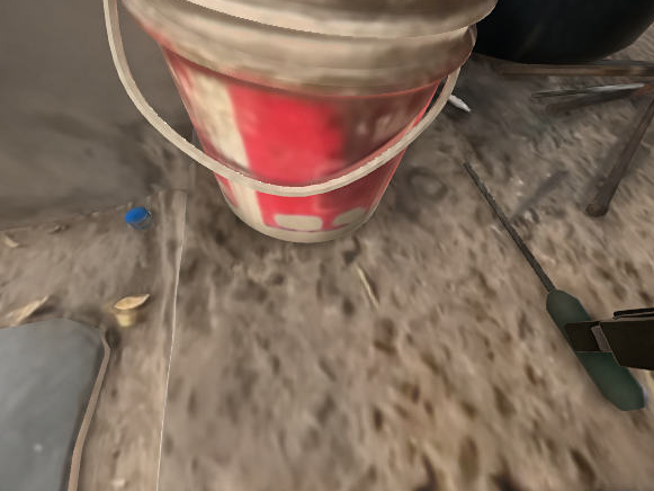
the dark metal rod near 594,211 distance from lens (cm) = 31.8
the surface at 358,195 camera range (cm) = 21.2
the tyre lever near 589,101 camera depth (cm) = 43.6
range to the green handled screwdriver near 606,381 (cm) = 21.3
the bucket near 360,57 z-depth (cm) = 11.7
